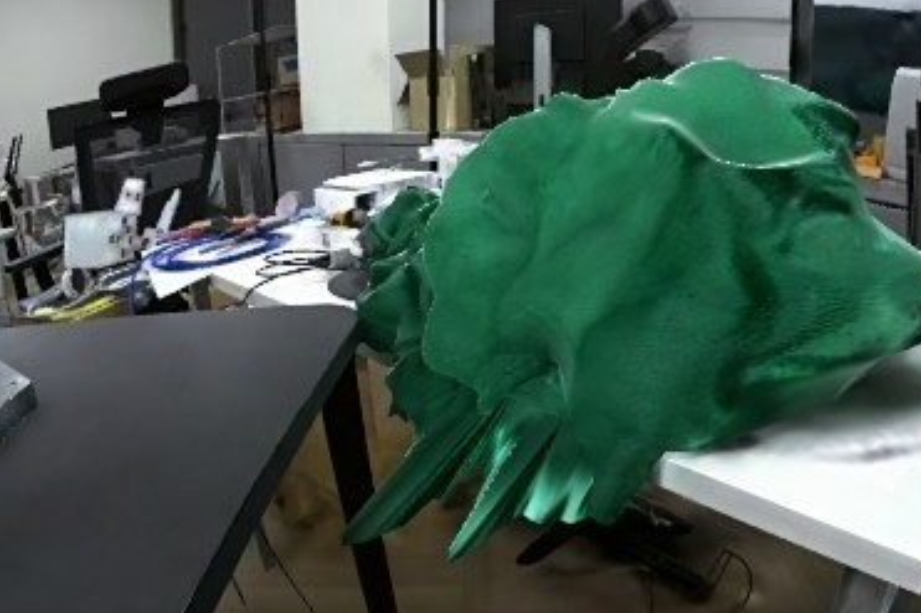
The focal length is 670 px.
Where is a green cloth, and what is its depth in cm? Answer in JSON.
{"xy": [520, 304], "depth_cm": 43.6}
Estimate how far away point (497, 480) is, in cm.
43.2
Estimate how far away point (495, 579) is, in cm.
135.7
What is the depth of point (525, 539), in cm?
147.8
